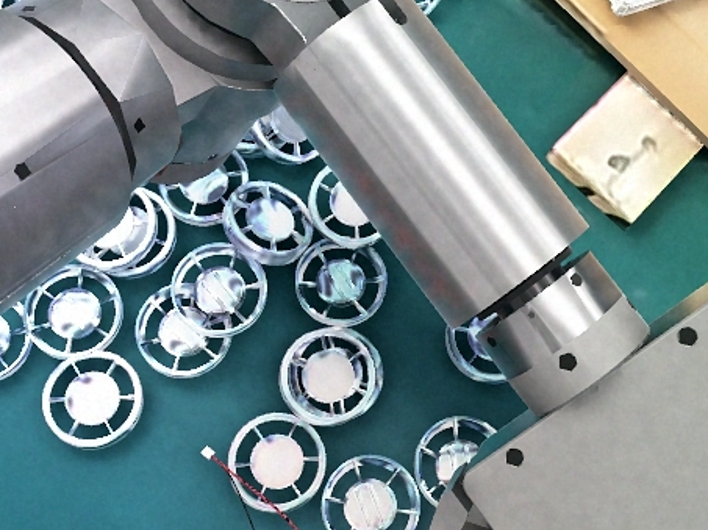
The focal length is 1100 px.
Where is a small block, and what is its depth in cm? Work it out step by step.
Position in the image: (627, 146)
Edges: (584, 112), (664, 188)
Size in the image = √((664 - 584)² + (188 - 112)²) = 110 px
True size ≈ 5.0 cm
Distance = focal length × true size / size in the image = 1100 × 5.0 / 110 = 50.0 cm
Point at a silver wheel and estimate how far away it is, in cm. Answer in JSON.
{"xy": [460, 452], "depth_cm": 45.8}
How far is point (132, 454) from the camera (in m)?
0.45
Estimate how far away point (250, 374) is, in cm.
46.3
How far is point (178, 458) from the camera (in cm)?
44.6
